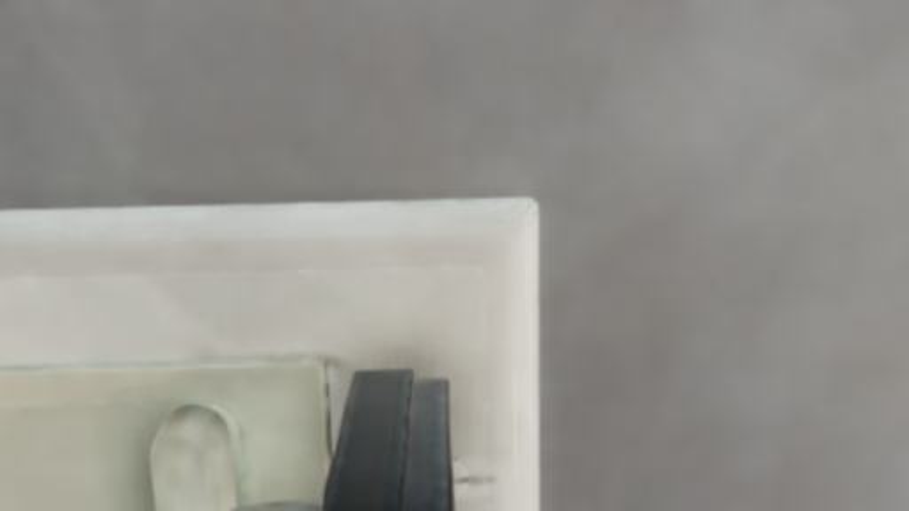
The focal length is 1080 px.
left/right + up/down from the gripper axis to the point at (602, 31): right: 1.0in, then up: 1.9in
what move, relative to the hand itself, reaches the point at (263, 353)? left: 0.7in, then up: 0.4in, then forward: 0.3in
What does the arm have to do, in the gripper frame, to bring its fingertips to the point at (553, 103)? right: 0.7in, then up: 1.6in, then forward: 0.6in
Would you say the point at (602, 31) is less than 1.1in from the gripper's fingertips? nope
